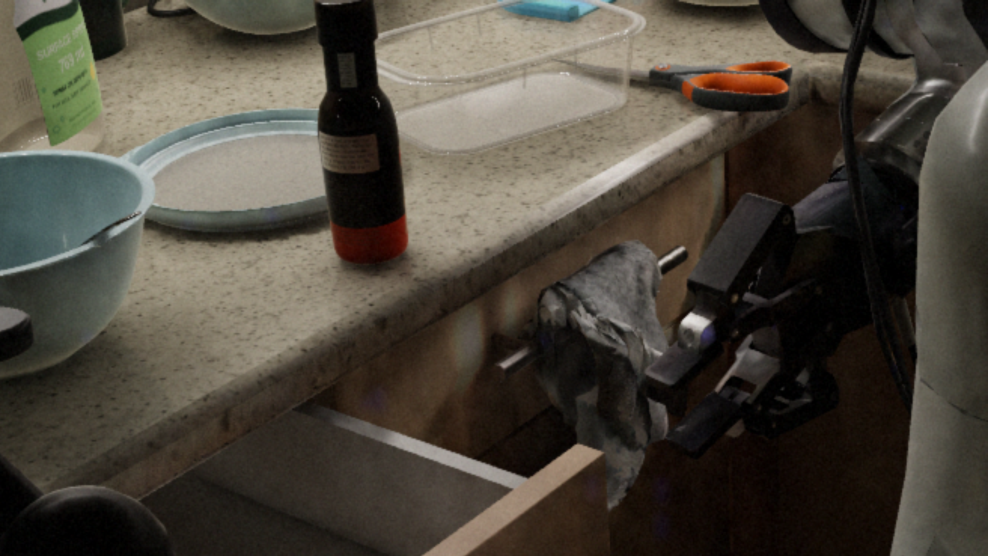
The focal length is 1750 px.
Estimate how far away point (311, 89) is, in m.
1.332
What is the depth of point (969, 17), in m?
0.887
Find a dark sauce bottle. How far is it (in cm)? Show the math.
Position in the image: (351, 152)
Edges: (348, 48), (372, 263)
Size in the image = √((372 - 348)² + (263 - 48)²) = 216 px
Actual size ≈ 12.8 cm
Depth = focal length × actual size / size in the image = 1750 × 12.8 / 216 = 103.7 cm
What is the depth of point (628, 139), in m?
1.181
